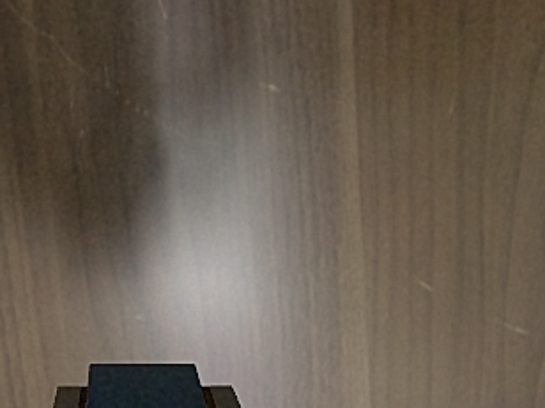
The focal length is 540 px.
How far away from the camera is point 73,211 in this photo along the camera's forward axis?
0.18 metres

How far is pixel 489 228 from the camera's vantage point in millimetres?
220

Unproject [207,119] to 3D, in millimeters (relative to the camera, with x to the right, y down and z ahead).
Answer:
(-23, -29, 184)

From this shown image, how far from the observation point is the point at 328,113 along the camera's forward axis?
195 mm

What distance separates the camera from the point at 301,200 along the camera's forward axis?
0.20 metres

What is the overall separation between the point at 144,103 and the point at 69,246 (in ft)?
0.19

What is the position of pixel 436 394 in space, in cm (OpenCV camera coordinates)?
(5.2, 6.5, 23.1)

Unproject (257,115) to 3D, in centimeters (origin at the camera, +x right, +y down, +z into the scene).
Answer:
(-0.7, -3.1, 18.8)

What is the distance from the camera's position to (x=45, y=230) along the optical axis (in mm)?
178

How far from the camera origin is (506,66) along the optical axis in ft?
0.68

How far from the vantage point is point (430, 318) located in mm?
223

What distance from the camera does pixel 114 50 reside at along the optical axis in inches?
6.67

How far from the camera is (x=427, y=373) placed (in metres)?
0.23
